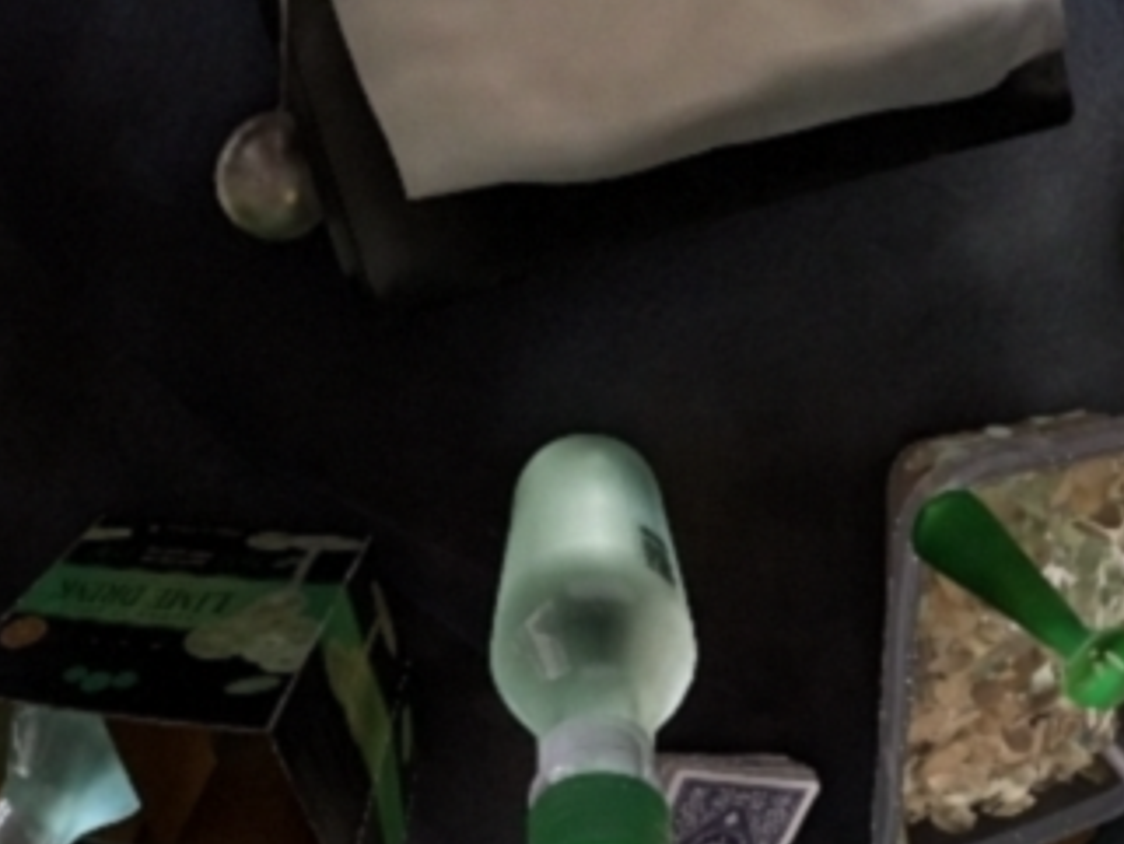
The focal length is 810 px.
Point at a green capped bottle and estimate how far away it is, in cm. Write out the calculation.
Position in the image: (572, 586)
Edges: (494, 624), (689, 614)
Apparent size = √((689 − 494)² + (624 − 614)²) = 195 px
Actual size ≈ 4.4 cm
Distance from the camera = focal length × actual size / apparent size = 810 × 4.4 / 195 = 18.3 cm
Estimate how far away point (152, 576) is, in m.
0.24
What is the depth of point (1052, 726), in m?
0.26
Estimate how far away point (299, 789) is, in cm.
17.8
